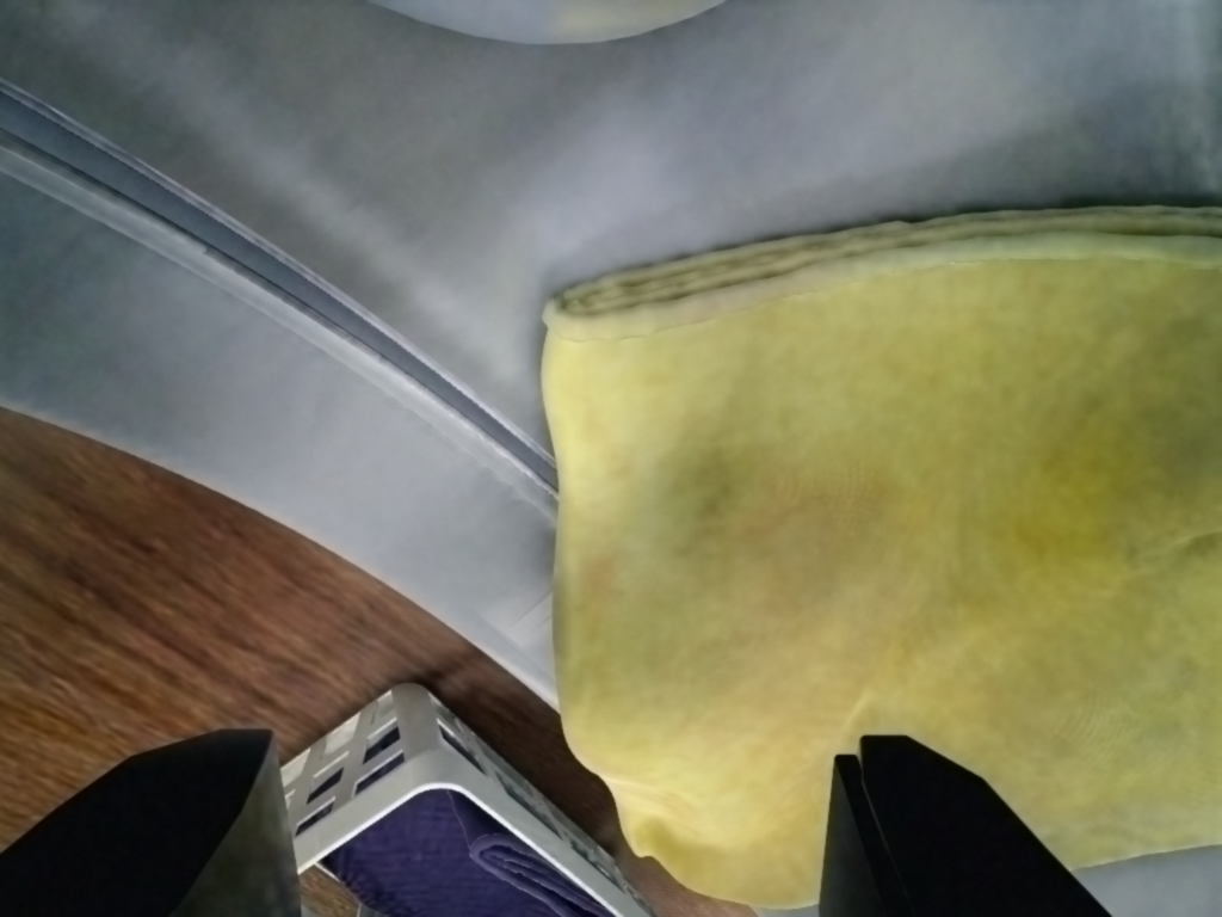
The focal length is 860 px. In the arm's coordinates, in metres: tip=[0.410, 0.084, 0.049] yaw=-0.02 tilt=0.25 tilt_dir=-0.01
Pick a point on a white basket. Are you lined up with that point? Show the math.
White basket: at (433, 764)
Where the gripper would land: (502, 548)
Error right in the image ≈ -0.013 m
Error up in the image ≈ -0.061 m
Image right, in the arm's axes = (cos(yaw), sin(yaw)) = (cos(-0.02), sin(-0.02)) = (1.000, -0.020)
Image up, in the arm's axes = (-sin(yaw), cos(yaw)) = (0.020, 1.000)
Move = error right × image right + error up × image up = -0.013 × (1.000, -0.020) + (-0.061) × (0.020, 1.000) = (-0.014, -0.061) m
Target = tip + move = (0.410, 0.084) + (-0.014, -0.061) = (0.396, 0.023) m
Distance to move = √((-0.014)² + (-0.061)²) = 0.063 m
Lined up (within 0.02 m)? 0.063 ≥ 0.02, so no
